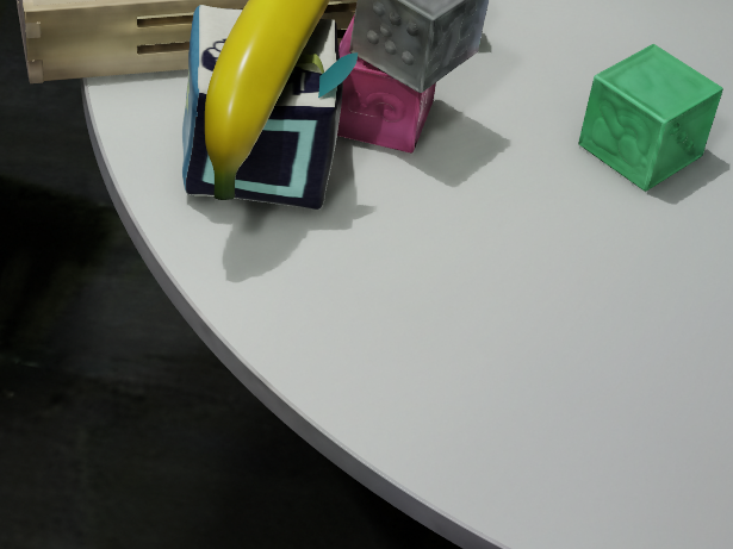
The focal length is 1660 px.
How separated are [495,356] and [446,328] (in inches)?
1.23

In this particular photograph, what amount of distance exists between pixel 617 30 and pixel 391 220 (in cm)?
24.8

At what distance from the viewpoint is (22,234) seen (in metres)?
1.947

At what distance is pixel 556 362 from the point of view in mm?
872

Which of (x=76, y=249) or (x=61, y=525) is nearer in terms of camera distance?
(x=61, y=525)

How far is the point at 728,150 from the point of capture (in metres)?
1.008

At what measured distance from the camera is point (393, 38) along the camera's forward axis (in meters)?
0.928

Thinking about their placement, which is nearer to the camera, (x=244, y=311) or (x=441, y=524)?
(x=441, y=524)

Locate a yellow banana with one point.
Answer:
(278,36)

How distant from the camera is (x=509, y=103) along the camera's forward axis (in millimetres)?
1023

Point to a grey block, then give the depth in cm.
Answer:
(433, 18), 89.6 cm

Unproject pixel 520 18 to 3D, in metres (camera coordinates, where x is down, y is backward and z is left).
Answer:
(-0.168, -1.086, -0.101)

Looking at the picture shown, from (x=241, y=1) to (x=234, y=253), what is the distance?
6.80 inches

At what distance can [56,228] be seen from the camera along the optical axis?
195.9 centimetres

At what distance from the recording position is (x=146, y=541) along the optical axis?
165.6 cm

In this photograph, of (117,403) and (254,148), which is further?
(117,403)

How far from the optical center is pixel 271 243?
0.916 meters

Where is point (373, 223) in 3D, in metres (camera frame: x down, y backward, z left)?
(-0.029, -0.935, -0.004)

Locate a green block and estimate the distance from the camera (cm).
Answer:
(645, 104), 95.0 cm

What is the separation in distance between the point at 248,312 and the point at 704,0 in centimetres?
43.0
